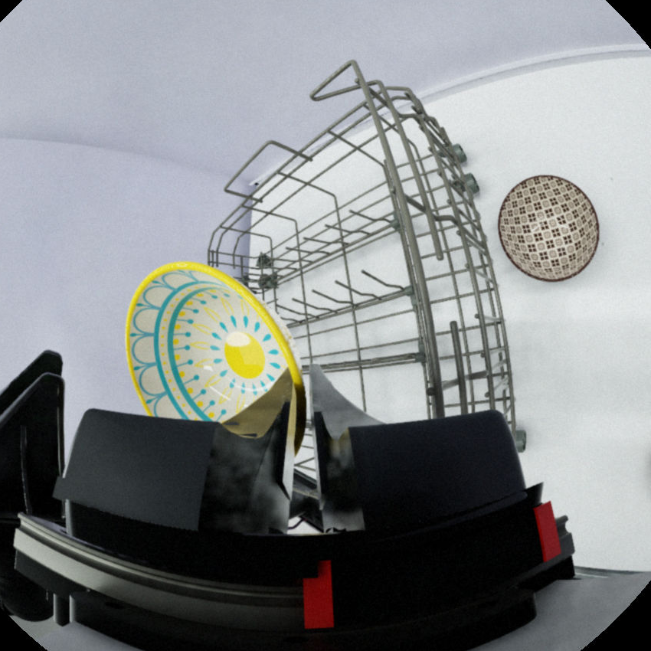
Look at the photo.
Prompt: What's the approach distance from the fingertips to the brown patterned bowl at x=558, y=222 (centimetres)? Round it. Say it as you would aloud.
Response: sixteen centimetres

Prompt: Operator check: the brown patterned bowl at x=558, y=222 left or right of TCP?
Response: right

